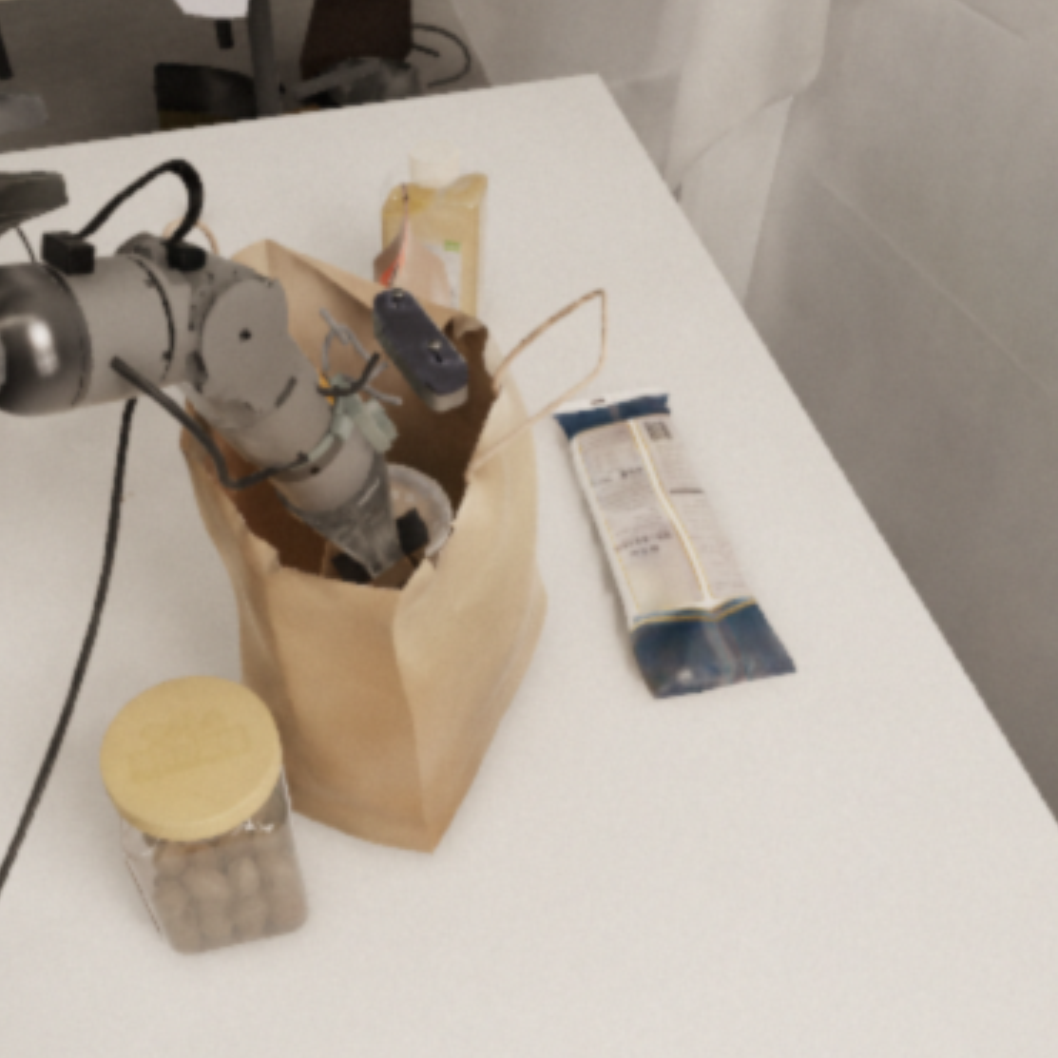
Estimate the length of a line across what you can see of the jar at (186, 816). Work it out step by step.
Physical size ~ 8.7 cm
Endpoints: (119, 831), (287, 794)
Apparent size = sqrt((287 - 119)**2 + (831 - 794)**2) = 172 px
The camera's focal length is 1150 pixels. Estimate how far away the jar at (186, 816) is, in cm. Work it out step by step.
Distance from the camera = focal length * physical size / apparent size = 1150 * 8.7 / 172 = 58.2 cm
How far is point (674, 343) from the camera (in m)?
1.006
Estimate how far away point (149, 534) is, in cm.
89.7
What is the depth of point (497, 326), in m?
1.033
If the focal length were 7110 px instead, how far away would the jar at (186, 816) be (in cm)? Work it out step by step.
Distance from the camera = focal length * physical size / apparent size = 7110 * 8.7 / 172 = 359.6 cm
